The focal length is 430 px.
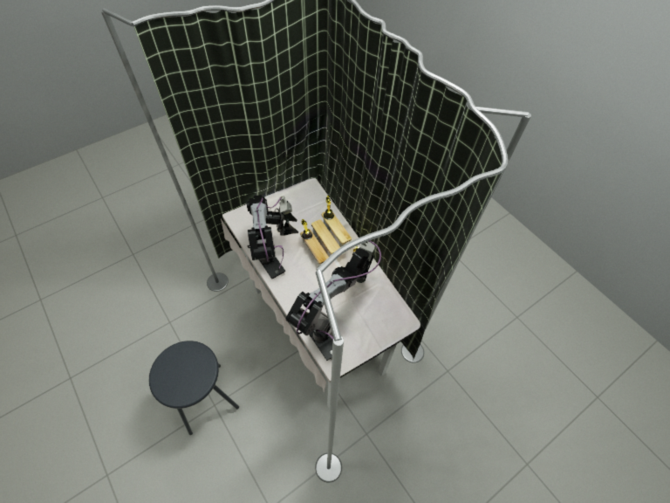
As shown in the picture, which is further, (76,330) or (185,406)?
(76,330)

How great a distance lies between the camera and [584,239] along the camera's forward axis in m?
2.753

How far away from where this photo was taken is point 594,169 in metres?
2.468

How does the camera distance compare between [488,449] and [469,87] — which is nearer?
[488,449]

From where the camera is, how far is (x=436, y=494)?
7.170 feet

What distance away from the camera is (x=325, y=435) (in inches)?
91.63

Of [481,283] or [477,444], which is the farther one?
[481,283]

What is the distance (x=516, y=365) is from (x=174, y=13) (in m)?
2.436

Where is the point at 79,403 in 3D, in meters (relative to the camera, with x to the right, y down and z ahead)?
(-1.408, 0.835, 2.390)

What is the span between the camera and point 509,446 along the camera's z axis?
2.317 meters

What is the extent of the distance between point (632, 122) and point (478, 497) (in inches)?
80.11

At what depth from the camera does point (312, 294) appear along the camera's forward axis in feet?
4.892

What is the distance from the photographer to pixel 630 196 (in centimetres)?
236.7

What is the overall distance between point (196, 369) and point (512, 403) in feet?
5.661

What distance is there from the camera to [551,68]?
238.9 centimetres

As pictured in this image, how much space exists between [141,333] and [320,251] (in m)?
1.350

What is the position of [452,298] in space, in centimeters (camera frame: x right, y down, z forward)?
(75.8, 30.1, 279.7)
